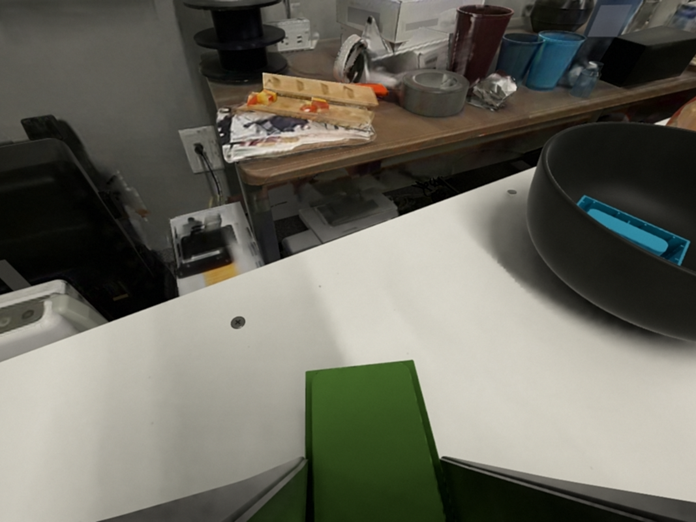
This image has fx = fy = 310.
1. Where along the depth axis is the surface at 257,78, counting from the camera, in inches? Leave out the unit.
26.4
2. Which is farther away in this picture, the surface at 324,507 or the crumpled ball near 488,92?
crumpled ball near 488,92
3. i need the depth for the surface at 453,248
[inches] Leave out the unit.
9.4
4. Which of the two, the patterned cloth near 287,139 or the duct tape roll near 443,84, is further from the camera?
duct tape roll
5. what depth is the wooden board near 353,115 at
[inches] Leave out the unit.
19.7
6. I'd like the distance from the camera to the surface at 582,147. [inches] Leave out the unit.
9.7
